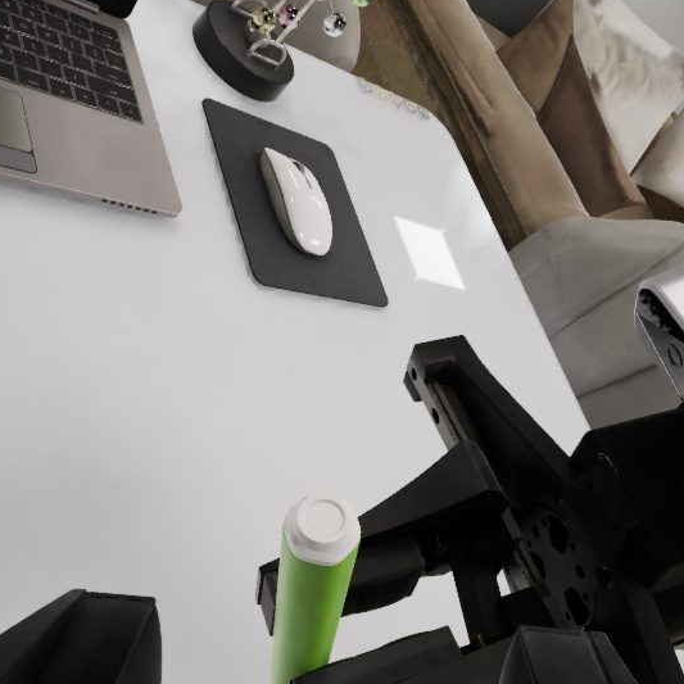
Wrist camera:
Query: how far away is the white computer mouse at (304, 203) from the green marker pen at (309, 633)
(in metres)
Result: About 0.550 meters.
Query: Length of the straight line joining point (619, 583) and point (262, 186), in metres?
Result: roughly 0.564 meters
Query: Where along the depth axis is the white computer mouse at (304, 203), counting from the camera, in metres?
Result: About 0.691 meters.
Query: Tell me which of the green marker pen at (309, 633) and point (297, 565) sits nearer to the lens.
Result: The closer one is point (297, 565).
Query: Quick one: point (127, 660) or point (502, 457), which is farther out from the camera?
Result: My answer is point (502, 457).
